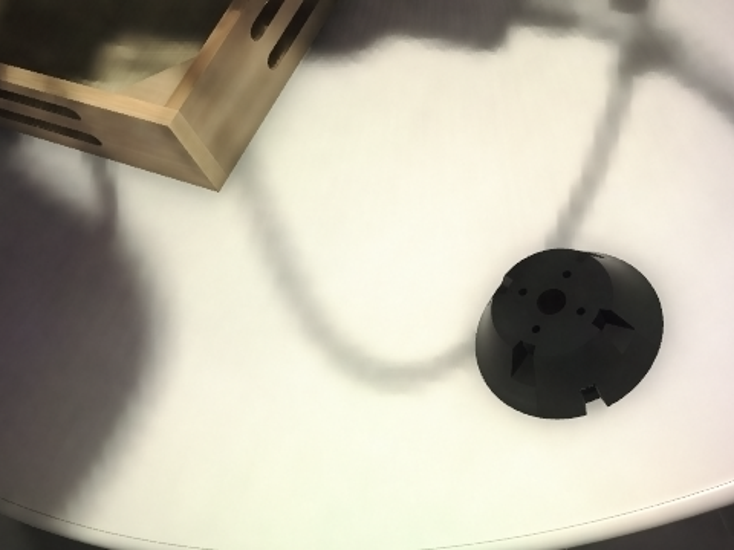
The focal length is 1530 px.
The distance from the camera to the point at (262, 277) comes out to 660 mm.
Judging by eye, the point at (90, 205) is 719 mm from the camera.
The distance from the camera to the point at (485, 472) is 572 mm.
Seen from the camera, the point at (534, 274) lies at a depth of 581 mm.
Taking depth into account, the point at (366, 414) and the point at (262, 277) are 90 mm apart.
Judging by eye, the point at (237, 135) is 695 mm from the camera.
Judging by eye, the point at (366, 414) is 604 mm from the camera.
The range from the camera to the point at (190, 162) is 679 mm.
